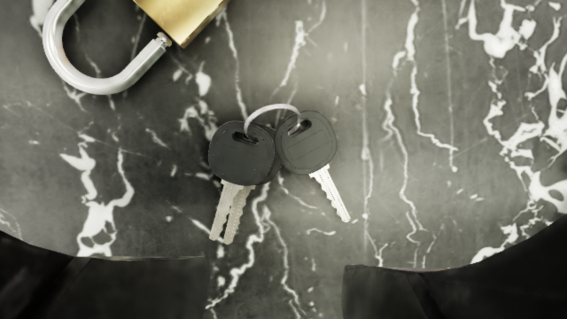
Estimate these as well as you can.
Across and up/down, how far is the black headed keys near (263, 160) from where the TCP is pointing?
left: 0.006m and up: 0.008m
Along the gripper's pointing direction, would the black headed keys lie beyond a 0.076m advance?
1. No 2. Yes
1.
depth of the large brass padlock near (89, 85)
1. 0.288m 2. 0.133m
2.
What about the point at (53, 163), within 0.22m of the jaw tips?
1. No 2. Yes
2.
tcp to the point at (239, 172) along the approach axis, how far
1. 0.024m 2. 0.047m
2.
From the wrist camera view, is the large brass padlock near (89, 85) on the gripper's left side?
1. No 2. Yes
2.
